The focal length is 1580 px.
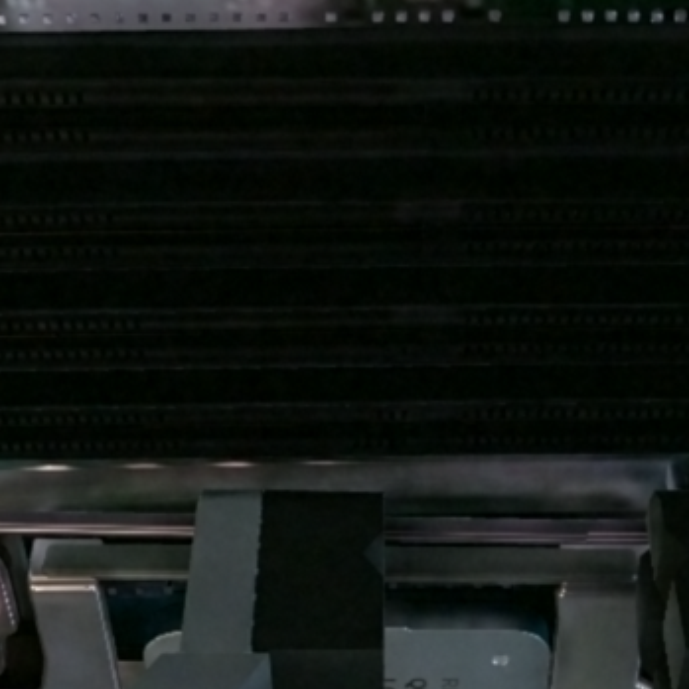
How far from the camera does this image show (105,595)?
0.148m

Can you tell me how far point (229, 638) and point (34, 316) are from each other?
1.17 inches

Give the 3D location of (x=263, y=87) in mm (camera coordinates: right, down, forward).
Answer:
(-6, -18, 109)

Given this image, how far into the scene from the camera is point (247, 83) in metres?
0.109

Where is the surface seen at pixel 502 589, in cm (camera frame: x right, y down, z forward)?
(1.5, 2.3, 15.0)

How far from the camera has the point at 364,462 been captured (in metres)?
0.140

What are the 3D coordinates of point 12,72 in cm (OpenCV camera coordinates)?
(-2.3, -1.9, 11.0)

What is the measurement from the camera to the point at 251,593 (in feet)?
0.380

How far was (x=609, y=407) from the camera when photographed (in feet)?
0.422

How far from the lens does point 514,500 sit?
143 millimetres

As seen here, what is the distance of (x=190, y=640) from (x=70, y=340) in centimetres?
2.7

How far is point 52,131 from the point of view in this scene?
11.2 cm

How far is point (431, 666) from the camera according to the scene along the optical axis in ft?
0.498

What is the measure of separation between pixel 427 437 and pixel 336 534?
1.5 cm

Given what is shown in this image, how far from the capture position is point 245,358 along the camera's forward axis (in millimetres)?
126
